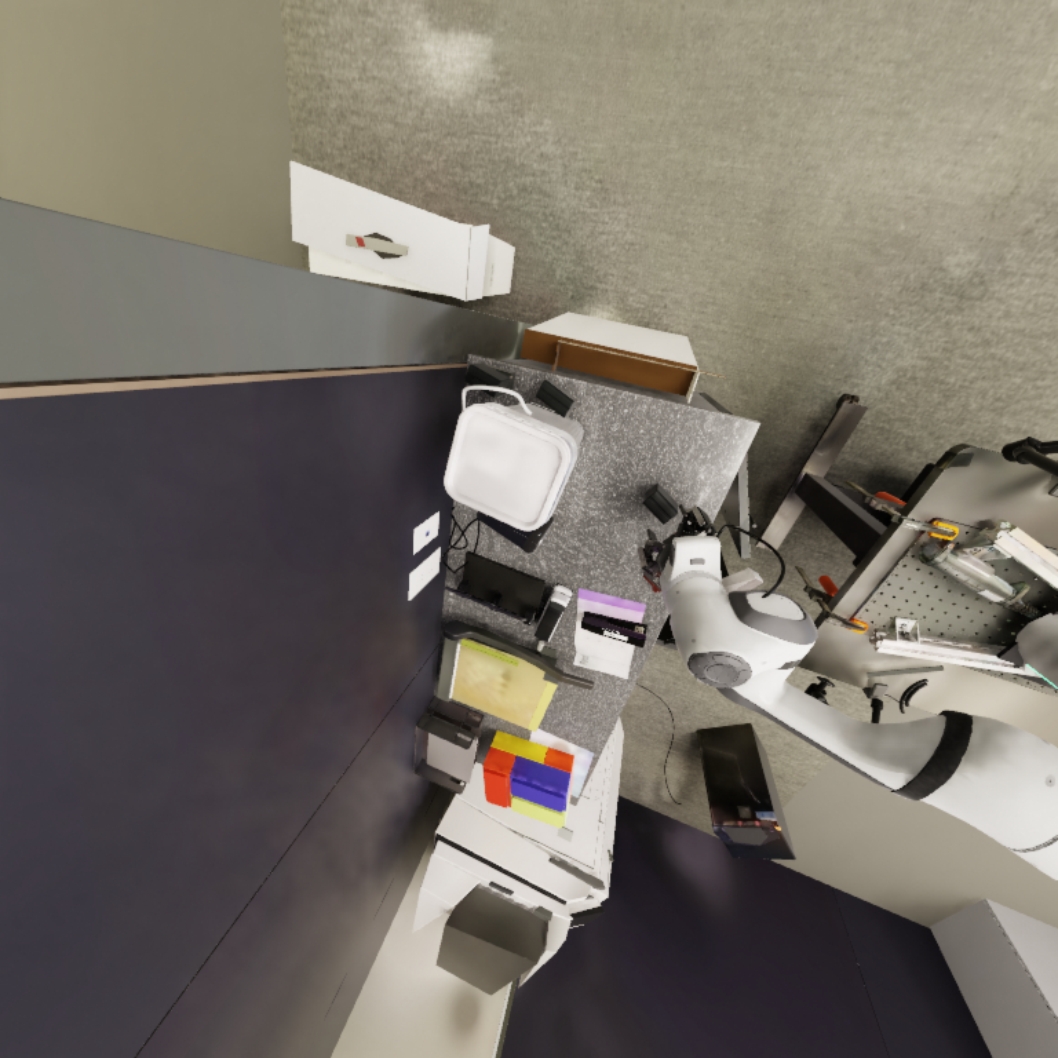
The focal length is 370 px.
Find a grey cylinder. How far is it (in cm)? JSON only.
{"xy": [958, 568], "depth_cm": 73.1}
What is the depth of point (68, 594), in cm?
29.6
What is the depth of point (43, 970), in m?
0.363
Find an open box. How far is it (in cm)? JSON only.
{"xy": [641, 365], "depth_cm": 96.6}
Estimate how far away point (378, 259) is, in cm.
121.1
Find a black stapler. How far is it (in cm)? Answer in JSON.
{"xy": [601, 623], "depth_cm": 97.2}
